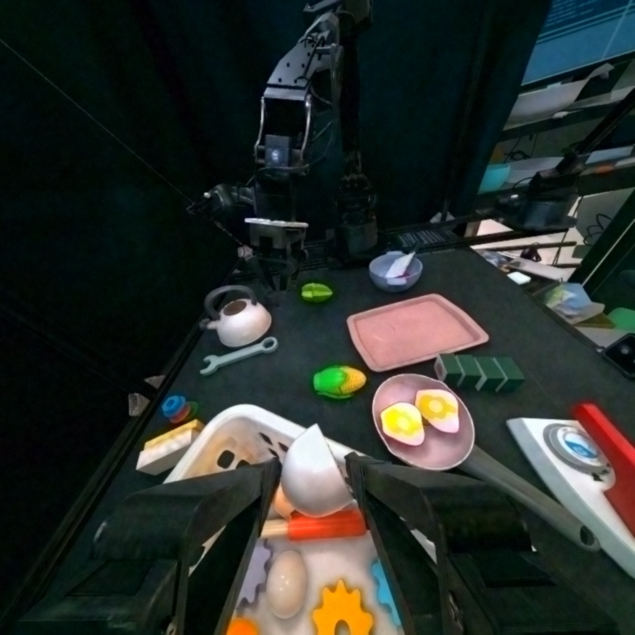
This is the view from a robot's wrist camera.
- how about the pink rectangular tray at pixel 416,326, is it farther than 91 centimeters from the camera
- No.
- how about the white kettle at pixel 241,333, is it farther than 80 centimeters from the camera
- No.
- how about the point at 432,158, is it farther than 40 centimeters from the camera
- Yes.
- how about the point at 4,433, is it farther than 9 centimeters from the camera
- Yes.
